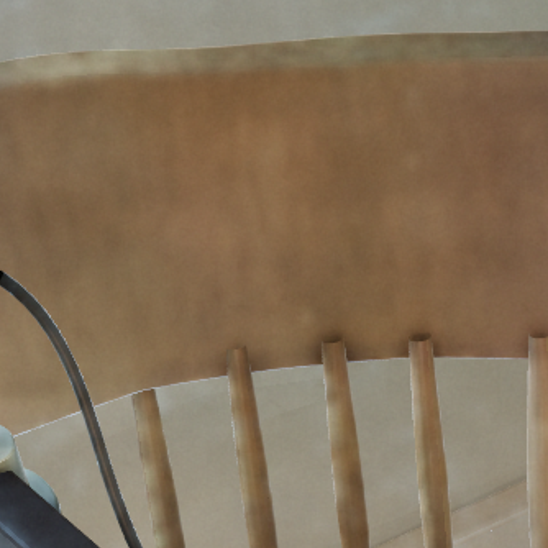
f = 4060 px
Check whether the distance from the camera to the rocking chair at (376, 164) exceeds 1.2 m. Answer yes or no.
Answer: yes
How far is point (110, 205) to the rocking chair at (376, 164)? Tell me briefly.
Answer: Best guess: 0.11 m.
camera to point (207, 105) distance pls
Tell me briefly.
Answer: Its depth is about 1.62 m.
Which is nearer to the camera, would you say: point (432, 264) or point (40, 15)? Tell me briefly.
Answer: Point (432, 264), I think.
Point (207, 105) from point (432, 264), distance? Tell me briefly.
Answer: Looks like 0.12 m.
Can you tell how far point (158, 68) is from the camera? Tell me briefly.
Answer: The camera is 1.61 m from point (158, 68).
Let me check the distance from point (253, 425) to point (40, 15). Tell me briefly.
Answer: 0.44 m or so.
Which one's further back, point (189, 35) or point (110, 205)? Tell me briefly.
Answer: That's point (189, 35).
